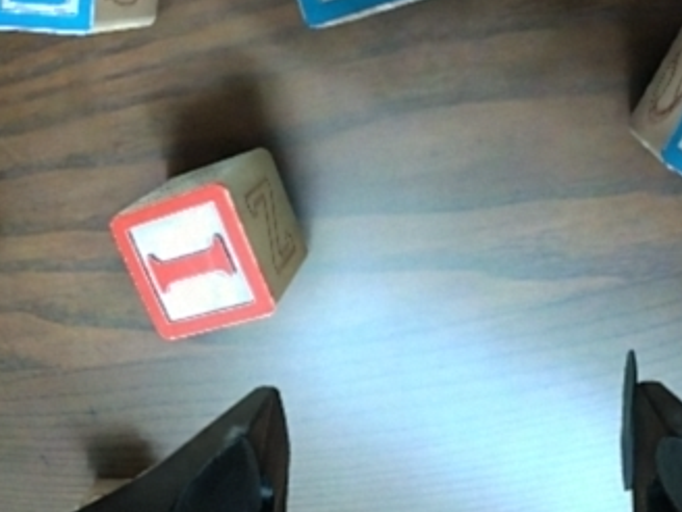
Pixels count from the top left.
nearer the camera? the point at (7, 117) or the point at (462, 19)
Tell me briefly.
The point at (462, 19) is the nearer one.
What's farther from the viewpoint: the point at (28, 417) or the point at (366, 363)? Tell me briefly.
The point at (28, 417) is deeper.
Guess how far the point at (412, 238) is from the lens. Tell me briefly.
The camera is 16.1 cm from the point at (412, 238).
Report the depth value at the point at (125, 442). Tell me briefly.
Roughly 20.7 cm from the viewpoint.
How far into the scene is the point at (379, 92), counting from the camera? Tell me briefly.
14.9 cm or so.
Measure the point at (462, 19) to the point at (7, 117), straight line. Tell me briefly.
~12.7 cm
